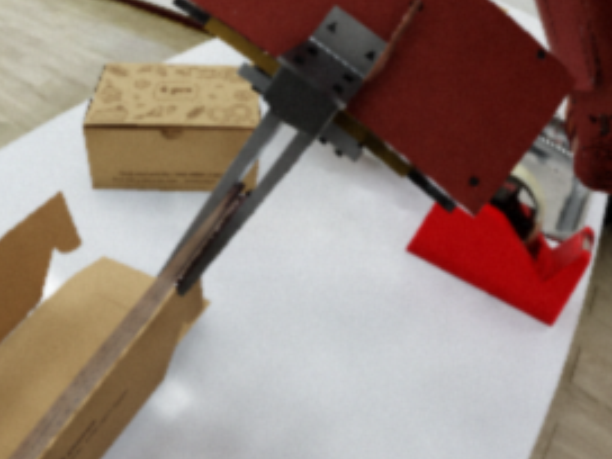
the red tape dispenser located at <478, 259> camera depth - 45.8 centimeters.
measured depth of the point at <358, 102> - 19.7 centimeters.
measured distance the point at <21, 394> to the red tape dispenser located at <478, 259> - 39.5 centimeters.
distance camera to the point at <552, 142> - 68.3 centimeters.
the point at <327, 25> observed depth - 19.0 centimeters.
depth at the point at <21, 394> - 32.0 centimeters.
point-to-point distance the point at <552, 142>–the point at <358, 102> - 59.3 centimeters.
